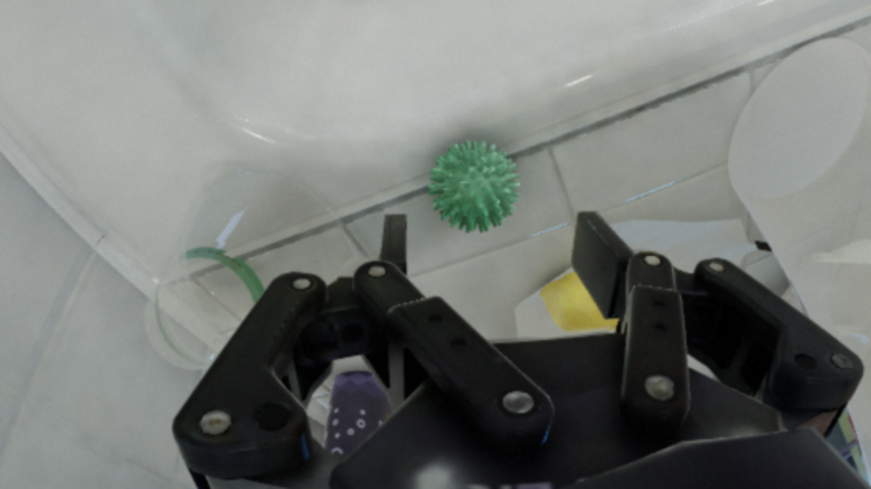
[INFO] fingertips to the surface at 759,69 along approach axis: 1.6 in.
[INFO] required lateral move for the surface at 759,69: Right.
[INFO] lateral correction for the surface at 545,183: Right.
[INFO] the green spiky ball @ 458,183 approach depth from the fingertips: 1.3 in.
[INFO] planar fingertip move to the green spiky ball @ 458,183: 0.3 in to the left; 0.3 in up.
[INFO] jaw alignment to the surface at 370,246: 1.9 in to the left; 1.8 in down.
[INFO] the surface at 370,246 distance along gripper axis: 3.2 in.
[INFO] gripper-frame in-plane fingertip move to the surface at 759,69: 5.7 in to the right; 2.4 in up.
